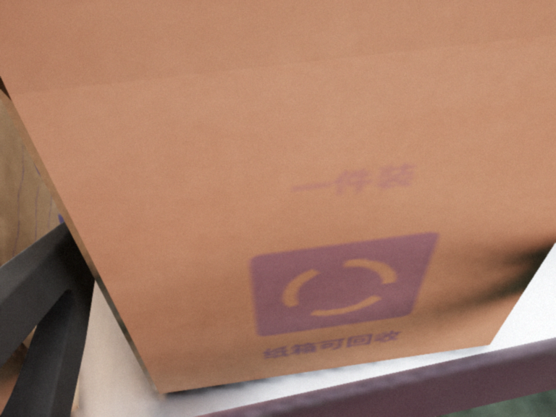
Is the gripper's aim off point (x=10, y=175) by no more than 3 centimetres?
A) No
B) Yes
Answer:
A)
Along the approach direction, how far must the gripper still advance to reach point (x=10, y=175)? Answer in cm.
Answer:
1.0 centimetres
